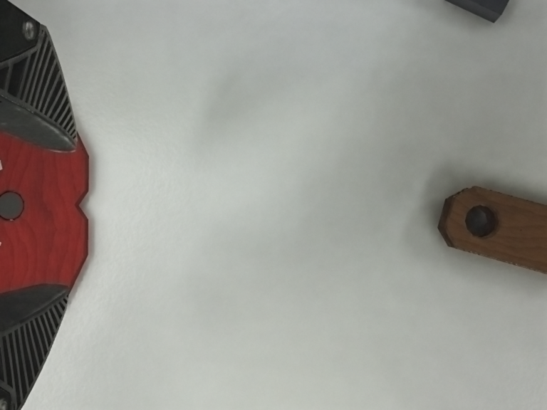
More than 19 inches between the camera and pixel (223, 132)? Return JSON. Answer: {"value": false}
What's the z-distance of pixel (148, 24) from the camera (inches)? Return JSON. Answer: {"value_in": 10.2}
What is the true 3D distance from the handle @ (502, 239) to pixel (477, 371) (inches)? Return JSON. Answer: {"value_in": 2.5}
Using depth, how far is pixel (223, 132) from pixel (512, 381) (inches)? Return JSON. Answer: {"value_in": 7.0}
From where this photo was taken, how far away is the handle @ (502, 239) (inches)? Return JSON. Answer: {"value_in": 8.9}
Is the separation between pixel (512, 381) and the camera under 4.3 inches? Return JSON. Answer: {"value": false}
